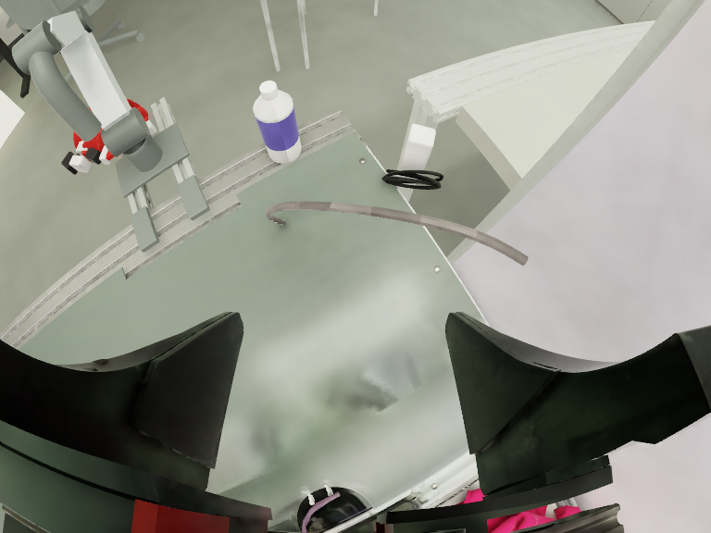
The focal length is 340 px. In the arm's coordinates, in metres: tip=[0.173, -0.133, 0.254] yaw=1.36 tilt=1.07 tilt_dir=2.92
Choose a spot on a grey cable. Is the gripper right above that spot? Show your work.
Grey cable: at (494, 241)
Spot straight below the gripper: (345, 338)
Gap right in the image ≈ 0.093 m
Gap up in the image ≈ 0.043 m
Image right, in the arm's axes = (cos(yaw), sin(yaw)) = (cos(1.36), sin(1.36)) = (0.209, 0.978)
Image up, in the arm's axes = (-sin(yaw), cos(yaw)) = (-0.978, 0.209)
Move = gap right × image right + gap up × image up = 0.093 × (0.209, 0.978) + 0.043 × (-0.978, 0.209) = (-0.023, 0.100) m
Goal = tip + move = (0.173, -0.133) + (-0.023, 0.100) = (0.150, -0.033) m
Length of the move = √((-0.023)² + 0.100²) = 0.103 m
Lined up (within 0.02 m)? 0.103 ≥ 0.02, so no
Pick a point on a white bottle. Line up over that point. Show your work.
White bottle: at (267, 107)
Spot straight below the gripper: (345, 338)
Gap right in the image ≈ -0.088 m
Gap up in the image ≈ 0.254 m
Image right, in the arm's axes = (cos(yaw), sin(yaw)) = (cos(1.36), sin(1.36)) = (0.209, 0.978)
Image up, in the arm's axes = (-sin(yaw), cos(yaw)) = (-0.978, 0.209)
Move = gap right × image right + gap up × image up = -0.088 × (0.209, 0.978) + 0.254 × (-0.978, 0.209) = (-0.267, -0.033) m
Goal = tip + move = (0.173, -0.133) + (-0.267, -0.033) = (-0.094, -0.166) m
Length of the move = √((-0.267)² + (-0.033)²) = 0.269 m
Lined up before moving (within 0.02 m)? 0.269 ≥ 0.02, so no
